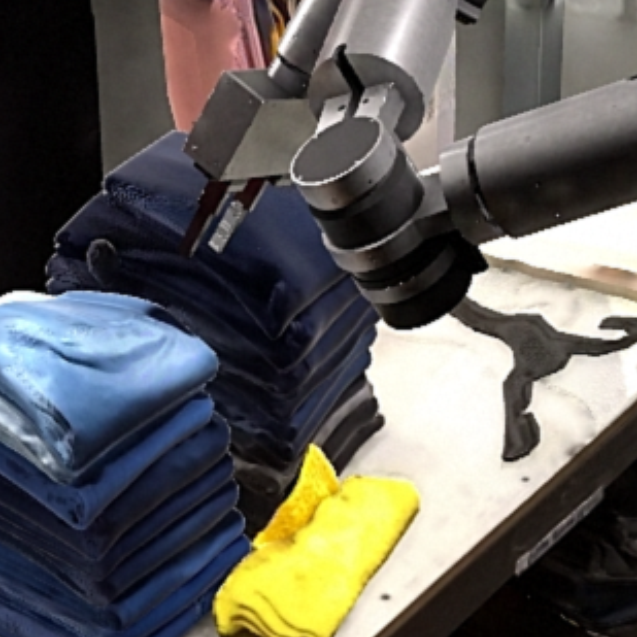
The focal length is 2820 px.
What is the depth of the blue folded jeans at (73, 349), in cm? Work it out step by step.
Real span ≈ 15.0 cm
Endpoints: (20, 301), (151, 420)
Span in the image = sqrt((151 - 20)^2 + (420 - 301)^2) = 177 px
Depth = focal length * real span / span in the image = 2820 * 15.0 / 177 = 239.0 cm
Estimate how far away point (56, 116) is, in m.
3.642
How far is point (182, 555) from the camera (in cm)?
232.4
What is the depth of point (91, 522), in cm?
221.1
